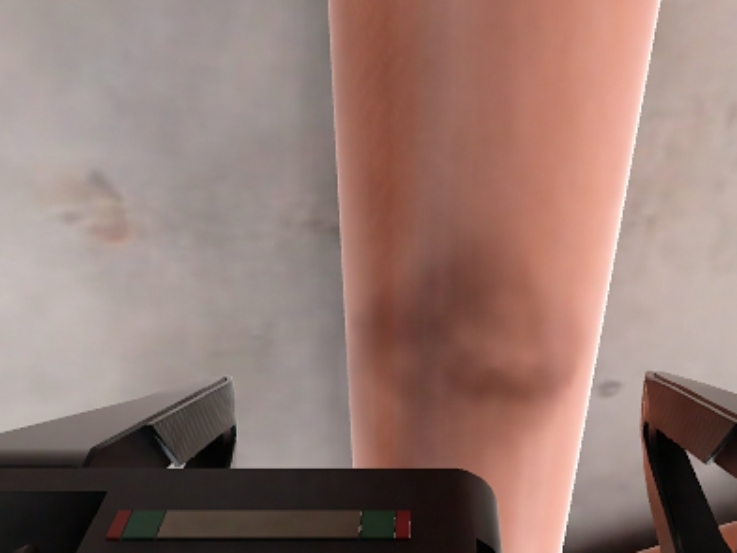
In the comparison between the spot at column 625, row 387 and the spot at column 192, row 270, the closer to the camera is the spot at column 192, row 270.
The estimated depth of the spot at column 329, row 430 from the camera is 0.295 m.
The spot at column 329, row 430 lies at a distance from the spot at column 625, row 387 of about 0.087 m.
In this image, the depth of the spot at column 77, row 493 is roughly 0.123 m.
